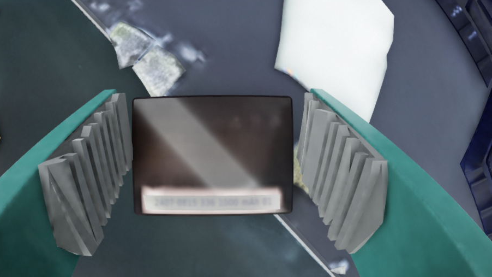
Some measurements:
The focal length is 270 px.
The span of the brown block at (171, 153) from edge to edge is 5 cm.
From the lens, the mottled whitish scrap at (153, 70) is about 12 cm away.
